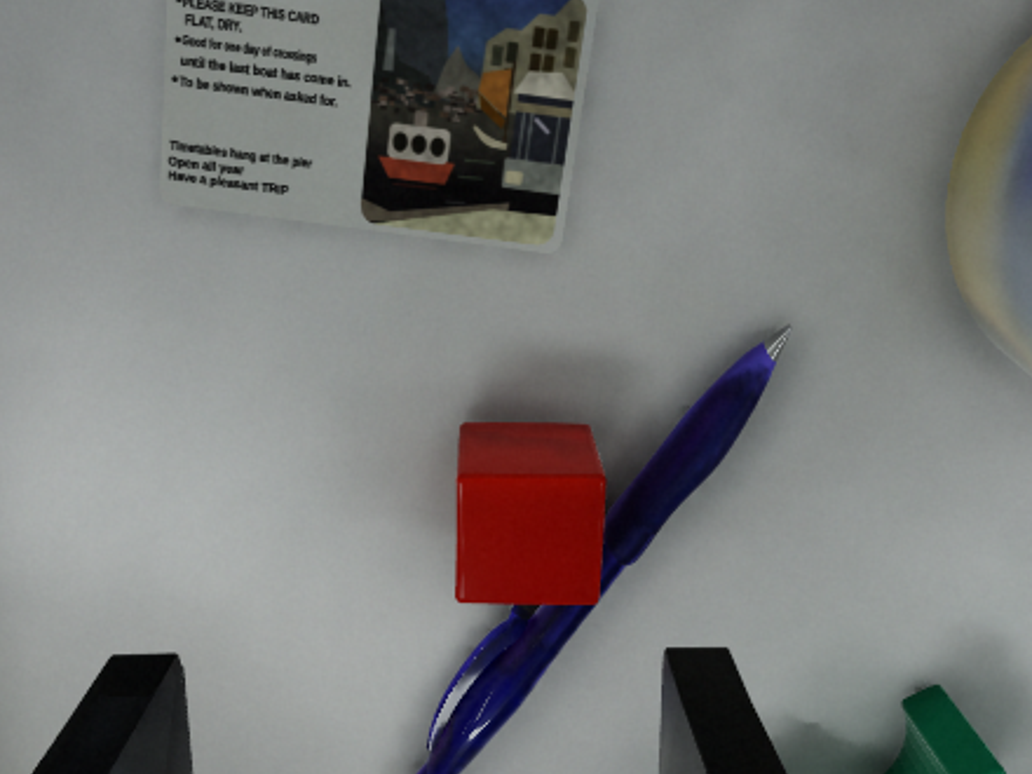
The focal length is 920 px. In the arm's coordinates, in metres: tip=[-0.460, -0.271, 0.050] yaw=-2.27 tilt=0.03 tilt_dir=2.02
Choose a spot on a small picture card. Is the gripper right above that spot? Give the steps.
Small picture card: pixel (458, 132)
Going straight down, the gripper lands at: (459, 399)
Offset right in the picture ≈ 0.001 m
Offset up in the picture ≈ 0.058 m
Picture right, in the arm's axes = (cos(yaw), sin(yaw)) = (cos(-2.27), sin(-2.27)) = (-0.644, -0.765)
Picture up, in the arm's axes = (-sin(yaw), cos(yaw)) = (0.765, -0.644)
Move = offset right × picture right + offset up × picture up = 0.001 × (-0.644, -0.765) + 0.058 × (0.765, -0.644) = (0.044, -0.038) m
New position = tip + move = (-0.460, -0.271) + (0.044, -0.038) = (-0.416, -0.309) m
Distance to move = √(0.044² + (-0.038)²) = 0.058 m
Lined up (within 0.02 m)? 0.058 ≥ 0.02, so no
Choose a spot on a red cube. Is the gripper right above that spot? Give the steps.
Red cube: pixel (526, 550)
Going straight down, the gripper lands at: (459, 399)
Offset right in the picture ≈ 0.014 m
Offset up in the picture ≈ -0.022 m
Picture right, in the arm's axes = (cos(yaw), sin(yaw)) = (cos(-2.27), sin(-2.27)) = (-0.644, -0.765)
Picture up, in the arm's axes = (-sin(yaw), cos(yaw)) = (0.765, -0.644)
Move = offset right × picture right + offset up × picture up = 0.014 × (-0.644, -0.765) + (-0.022) × (0.765, -0.644) = (-0.026, 0.003) m
New position = tip + move = (-0.460, -0.271) + (-0.026, 0.003) = (-0.486, -0.268) m
Distance to move = √((-0.026)² + 0.003²) = 0.026 m
Lined up (within 0.02 m)? 0.026 ≥ 0.02, so no
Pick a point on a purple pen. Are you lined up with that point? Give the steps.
Purple pen: pixel (489, 676)
Going straight down, the gripper lands at: (459, 399)
Offset right in the picture ≈ 0.006 m
Offset up in the picture ≈ -0.067 m
Picture right, in the arm's axes = (cos(yaw), sin(yaw)) = (cos(-2.27), sin(-2.27)) = (-0.644, -0.765)
Picture up, in the arm's axes = (-sin(yaw), cos(yaw)) = (0.765, -0.644)
Move = offset right × picture right + offset up × picture up = 0.006 × (-0.644, -0.765) + (-0.067) × (0.765, -0.644) = (-0.055, 0.039) m
New position = tip + move = (-0.460, -0.271) + (-0.055, 0.039) = (-0.515, -0.232) m
Distance to move = √((-0.055)² + 0.039²) = 0.067 m
Lined up (within 0.02 m)? 0.067 ≥ 0.02, so no
